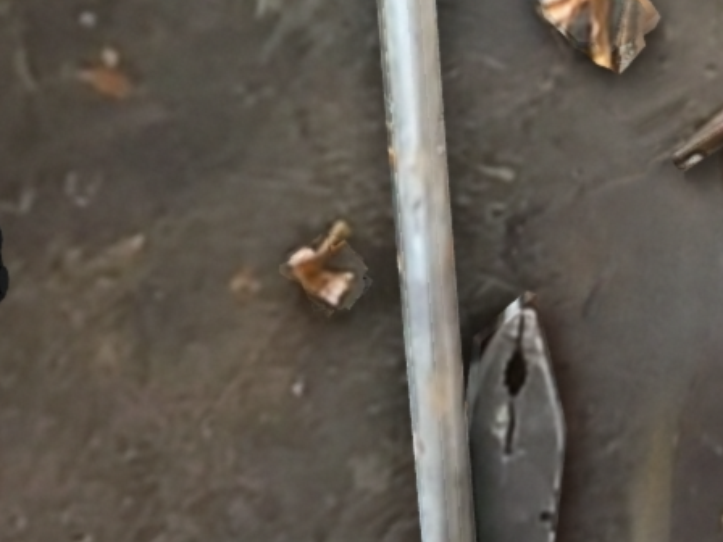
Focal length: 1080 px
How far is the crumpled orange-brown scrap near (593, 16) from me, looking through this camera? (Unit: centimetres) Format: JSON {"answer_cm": 27.4}
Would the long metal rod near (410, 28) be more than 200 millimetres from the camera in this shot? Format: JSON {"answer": true}
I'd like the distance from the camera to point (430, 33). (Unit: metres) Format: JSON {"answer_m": 0.255}
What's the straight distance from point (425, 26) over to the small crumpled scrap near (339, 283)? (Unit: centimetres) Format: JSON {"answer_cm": 6.7}
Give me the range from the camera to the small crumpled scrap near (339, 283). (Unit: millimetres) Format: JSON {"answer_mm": 273}
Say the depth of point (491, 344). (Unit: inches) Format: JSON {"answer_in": 10.9}
